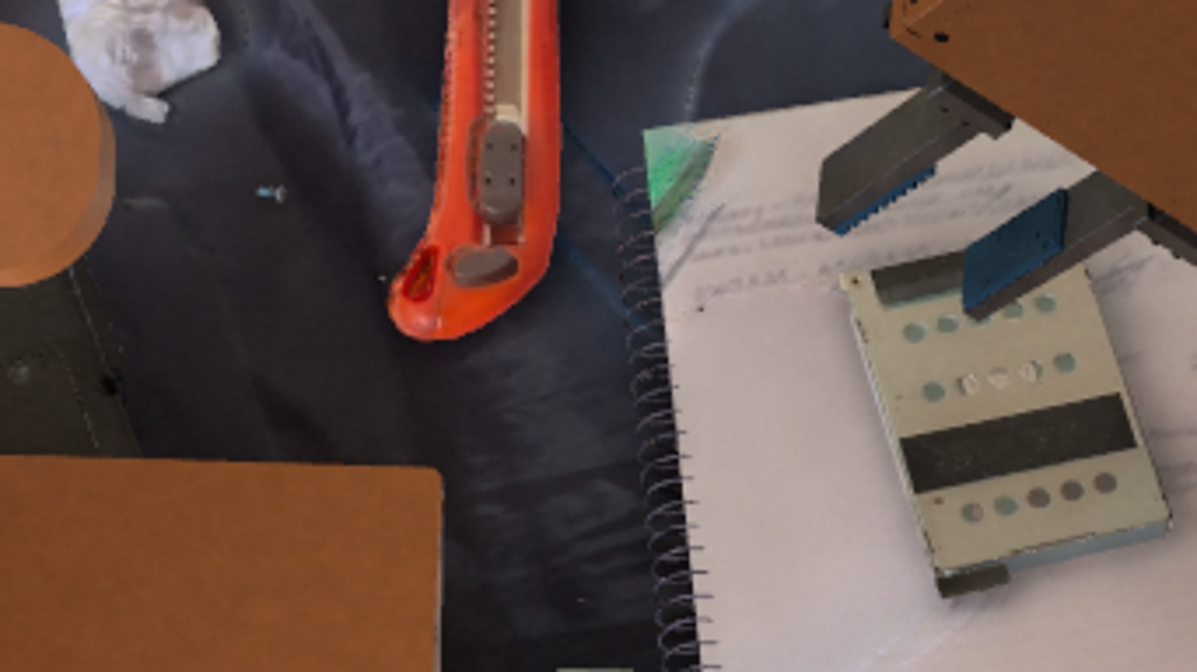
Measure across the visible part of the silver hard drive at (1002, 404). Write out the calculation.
Physical span ≈ 7.4 cm
Opposite edges: (889, 441), (1119, 368)
Span in pixels = √((1119 - 889)² + (441 - 368)²) = 241 px
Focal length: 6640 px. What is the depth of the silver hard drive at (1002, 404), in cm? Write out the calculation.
Depth = focal length × physical span / span in pixels = 6640 × 7.4 / 241 = 203.9 cm
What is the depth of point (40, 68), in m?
1.124
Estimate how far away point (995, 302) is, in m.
1.909
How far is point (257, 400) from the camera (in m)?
2.035
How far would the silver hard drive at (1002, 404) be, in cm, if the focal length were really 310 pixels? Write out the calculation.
Depth = focal length × physical span / span in pixels = 310 × 7.4 / 241 = 9.5 cm
